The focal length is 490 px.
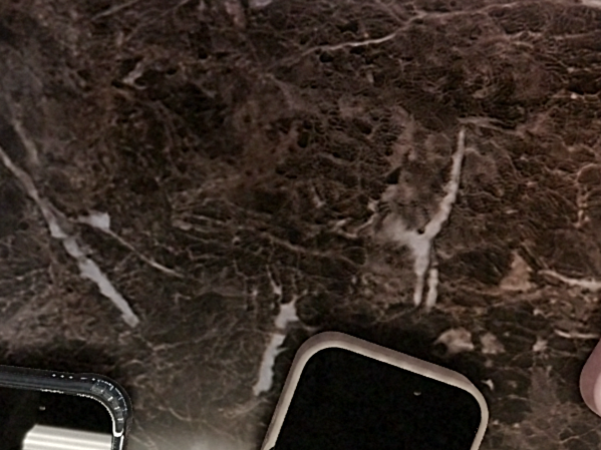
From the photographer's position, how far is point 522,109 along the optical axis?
0.612ft

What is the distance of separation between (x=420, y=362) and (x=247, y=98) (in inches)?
4.69

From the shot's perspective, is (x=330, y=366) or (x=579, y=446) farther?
(x=579, y=446)

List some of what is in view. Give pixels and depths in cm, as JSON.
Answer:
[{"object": "beige phone case", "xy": [371, 352], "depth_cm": 18.0}, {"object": "pink phone case", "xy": [588, 383], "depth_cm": 19.3}, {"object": "clear phone case", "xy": [95, 386], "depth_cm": 17.5}]

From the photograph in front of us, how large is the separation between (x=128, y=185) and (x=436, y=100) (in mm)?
120

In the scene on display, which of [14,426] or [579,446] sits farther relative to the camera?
[579,446]

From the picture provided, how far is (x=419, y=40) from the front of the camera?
0.181 meters

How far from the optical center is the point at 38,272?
0.594 ft

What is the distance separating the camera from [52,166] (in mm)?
177

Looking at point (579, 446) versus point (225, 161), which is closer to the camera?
point (225, 161)

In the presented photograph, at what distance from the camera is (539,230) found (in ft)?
0.632

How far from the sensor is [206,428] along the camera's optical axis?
0.193 m

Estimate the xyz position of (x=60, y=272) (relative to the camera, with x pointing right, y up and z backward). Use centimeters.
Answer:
(-9.0, -1.8, -18.2)

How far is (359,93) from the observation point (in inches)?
7.15

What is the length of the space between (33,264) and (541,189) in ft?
0.642

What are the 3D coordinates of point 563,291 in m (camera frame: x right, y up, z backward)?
(0.104, -0.026, -0.196)

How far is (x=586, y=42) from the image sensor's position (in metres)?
0.185

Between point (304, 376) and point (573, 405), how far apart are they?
0.113 metres
